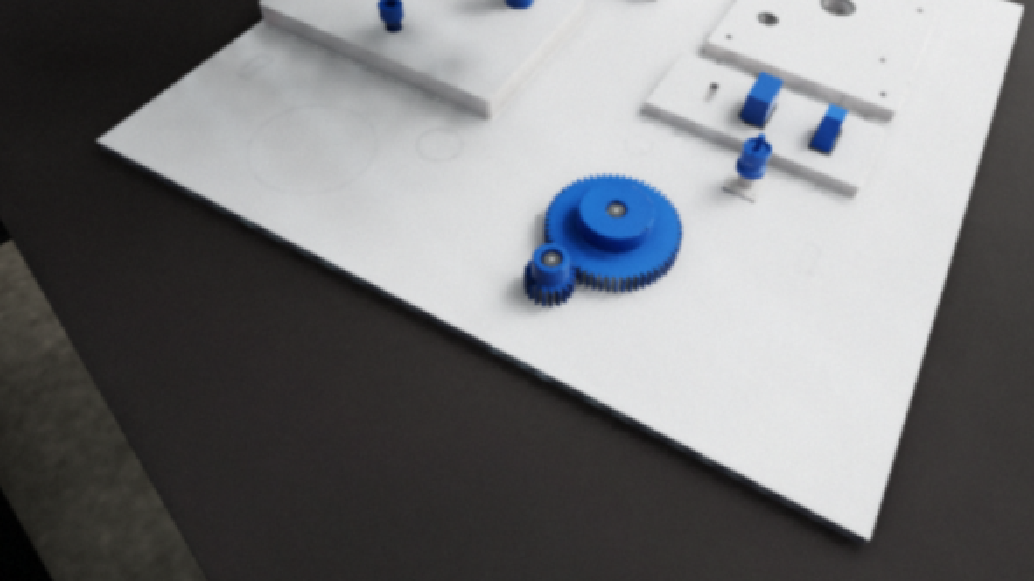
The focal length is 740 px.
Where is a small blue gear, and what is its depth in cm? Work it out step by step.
Position in the image: (564, 280)
Edge pixels: (549, 243), (549, 308)
Span in pixels = 308 - 243 = 65 px
True span: about 2.8 cm
Distance = focal length * true span / span in pixels = 740 * 2.8 / 65 = 31.9 cm
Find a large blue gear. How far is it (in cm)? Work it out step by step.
Position in the image: (590, 238)
Edge pixels: (546, 217), (678, 250)
Span in pixels = sqrt((678 - 546)^2 + (250 - 217)^2) = 136 px
True span: about 6.1 cm
Distance = focal length * true span / span in pixels = 740 * 6.1 / 136 = 33.2 cm
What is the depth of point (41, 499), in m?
1.006
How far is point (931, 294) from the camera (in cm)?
33.3
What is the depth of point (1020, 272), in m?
0.352
